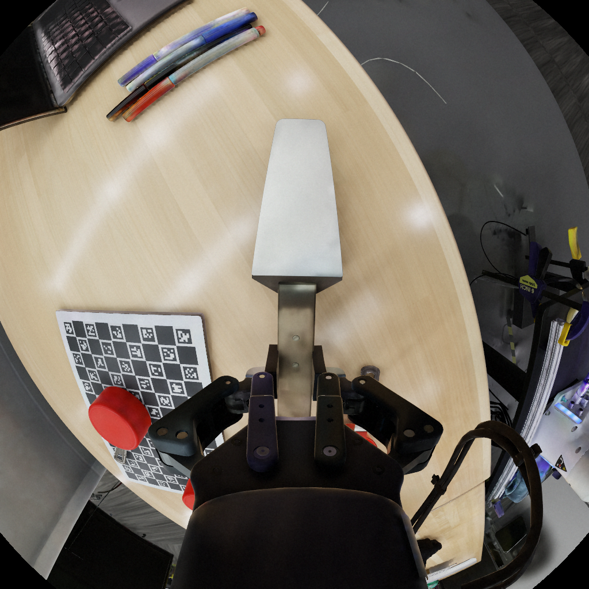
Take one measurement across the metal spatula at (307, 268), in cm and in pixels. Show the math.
Real size ≈ 6.0 cm
Opposite edges: (251, 268), (342, 268)
Apparent size = 342 - 251 = 91 px
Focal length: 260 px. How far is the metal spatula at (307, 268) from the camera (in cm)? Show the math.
Distance from the camera = focal length × real size / apparent size = 260 × 6.0 / 91 = 17.1 cm
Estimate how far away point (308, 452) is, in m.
0.090
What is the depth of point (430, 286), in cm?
21.8
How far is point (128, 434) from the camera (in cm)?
21.2
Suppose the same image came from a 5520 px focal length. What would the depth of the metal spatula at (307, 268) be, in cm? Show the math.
Distance from the camera = focal length × real size / apparent size = 5520 × 6.0 / 91 = 364.0 cm
